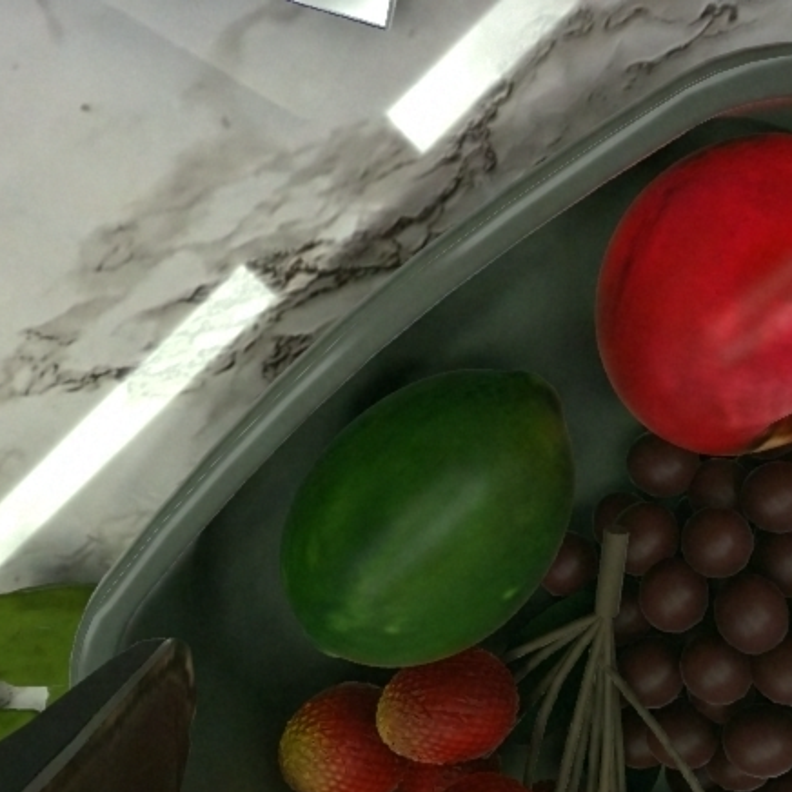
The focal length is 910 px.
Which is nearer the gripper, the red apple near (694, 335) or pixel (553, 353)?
the red apple near (694, 335)
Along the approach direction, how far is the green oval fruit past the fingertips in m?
0.081 meters
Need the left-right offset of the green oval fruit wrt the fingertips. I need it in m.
0.021 meters left
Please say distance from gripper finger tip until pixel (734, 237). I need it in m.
0.106 meters
